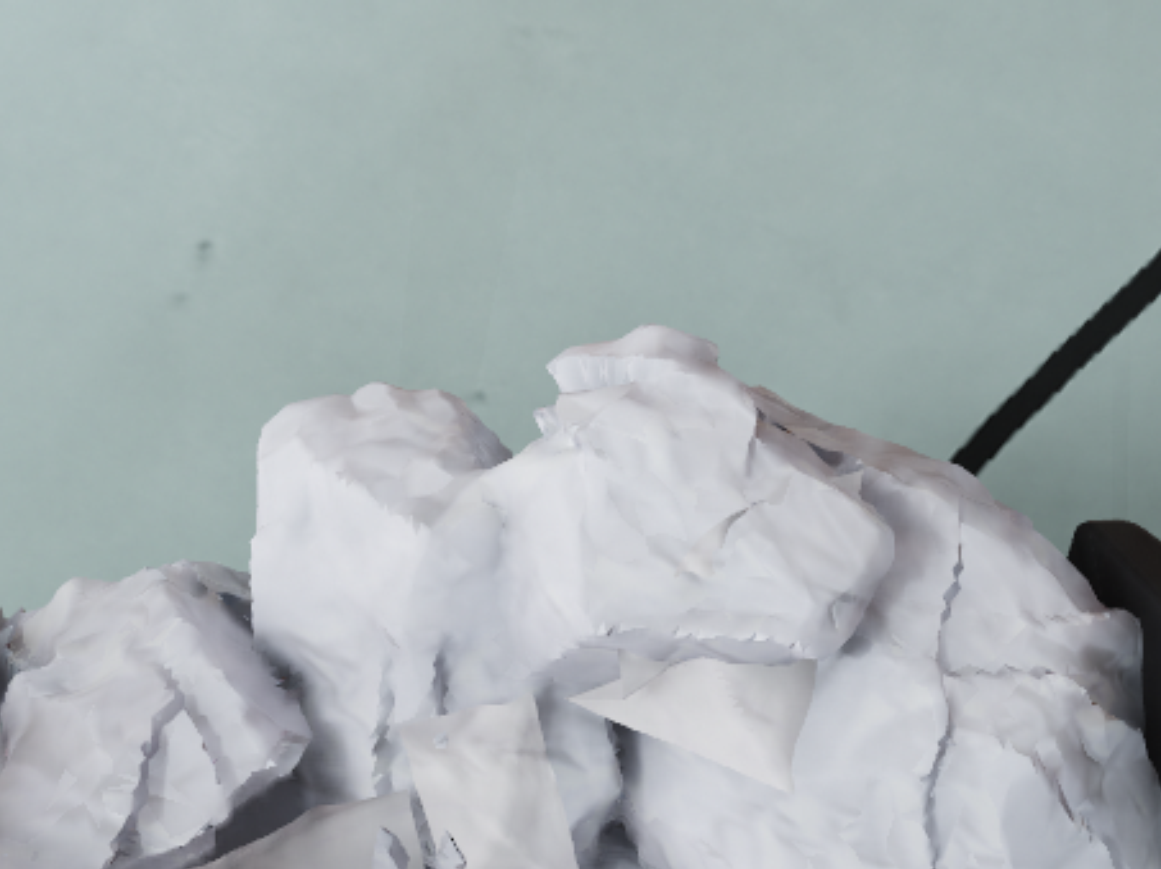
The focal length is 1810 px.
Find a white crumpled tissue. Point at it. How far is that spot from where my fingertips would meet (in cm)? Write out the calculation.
Where the fingertips would meet: pixel (488, 592), depth ≈ 10.9 cm
White crumpled tissue: pixel (554, 706), depth ≈ 9.3 cm
Ahead = object depth − fingertip depth = 9.3 − 10.9 = -1.6 cm
Right of the fingertips ≈ 0.3 cm
Down from the fingertips ≈ 0.3 cm
Straight-line distance = √(ahead² + right² + down²) = √((-1.6)² + 0.3² + 0.3²) = 1.7 cm
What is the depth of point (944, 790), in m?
0.088
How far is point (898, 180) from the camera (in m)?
0.155
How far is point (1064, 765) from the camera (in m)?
0.088
